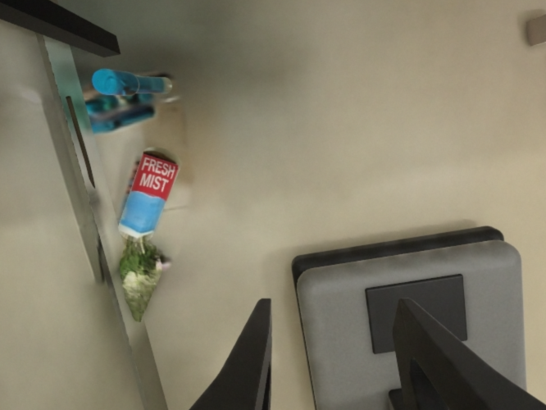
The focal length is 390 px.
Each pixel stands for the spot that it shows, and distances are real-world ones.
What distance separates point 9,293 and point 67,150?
33.7 cm

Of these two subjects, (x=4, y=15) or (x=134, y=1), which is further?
(x=134, y=1)

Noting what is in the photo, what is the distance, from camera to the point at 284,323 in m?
1.01

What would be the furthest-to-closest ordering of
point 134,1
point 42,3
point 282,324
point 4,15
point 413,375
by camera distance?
point 282,324 → point 134,1 → point 42,3 → point 4,15 → point 413,375

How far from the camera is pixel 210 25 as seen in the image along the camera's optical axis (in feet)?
2.83

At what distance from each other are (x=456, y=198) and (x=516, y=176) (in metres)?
0.15

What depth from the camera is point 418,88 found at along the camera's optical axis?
881 millimetres

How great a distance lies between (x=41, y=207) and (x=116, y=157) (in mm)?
251

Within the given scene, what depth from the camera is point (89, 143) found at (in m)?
0.89

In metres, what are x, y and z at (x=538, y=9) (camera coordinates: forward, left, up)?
(0.841, -0.592, 0.436)

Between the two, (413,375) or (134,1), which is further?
(134,1)

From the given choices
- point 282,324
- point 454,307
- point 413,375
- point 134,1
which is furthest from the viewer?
point 282,324

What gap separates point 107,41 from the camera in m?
0.82

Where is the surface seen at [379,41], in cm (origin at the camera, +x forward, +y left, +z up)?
(86.2, -24.0, 37.0)

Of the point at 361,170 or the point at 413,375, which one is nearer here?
the point at 413,375

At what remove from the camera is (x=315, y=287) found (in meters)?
0.79

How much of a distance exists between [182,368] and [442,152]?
869 millimetres

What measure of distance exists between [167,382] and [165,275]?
309mm

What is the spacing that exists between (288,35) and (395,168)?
0.40 m

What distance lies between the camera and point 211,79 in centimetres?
88.7

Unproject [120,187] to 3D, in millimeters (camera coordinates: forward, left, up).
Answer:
(944, 368, 43)

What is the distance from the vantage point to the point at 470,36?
2.807 feet

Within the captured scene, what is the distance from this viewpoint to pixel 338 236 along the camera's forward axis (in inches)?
37.74
